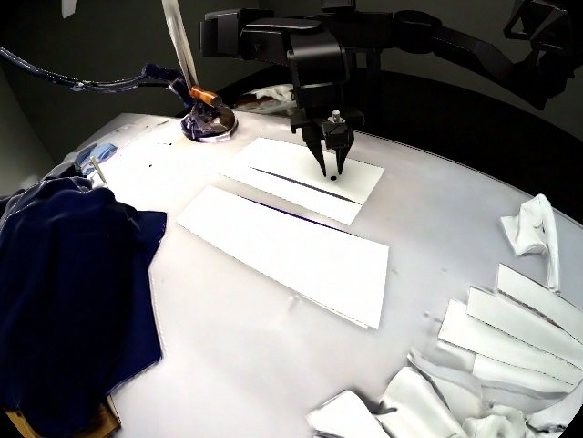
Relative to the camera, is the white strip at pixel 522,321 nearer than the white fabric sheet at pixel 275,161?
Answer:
yes
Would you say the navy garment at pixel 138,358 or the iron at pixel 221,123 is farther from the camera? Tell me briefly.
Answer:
The iron, by depth.
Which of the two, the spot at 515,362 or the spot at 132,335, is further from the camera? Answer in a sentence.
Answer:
The more distant is the spot at 132,335.
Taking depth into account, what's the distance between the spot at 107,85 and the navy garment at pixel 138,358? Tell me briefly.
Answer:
Straight line: 0.631 m.
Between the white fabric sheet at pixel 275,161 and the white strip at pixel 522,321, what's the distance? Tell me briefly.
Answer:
About 0.472 m.
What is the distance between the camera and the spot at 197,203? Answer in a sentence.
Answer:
Its depth is about 0.400 m.
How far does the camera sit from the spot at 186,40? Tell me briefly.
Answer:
Roughly 0.466 m from the viewpoint.
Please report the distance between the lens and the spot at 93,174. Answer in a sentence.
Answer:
It's about 0.710 m away.
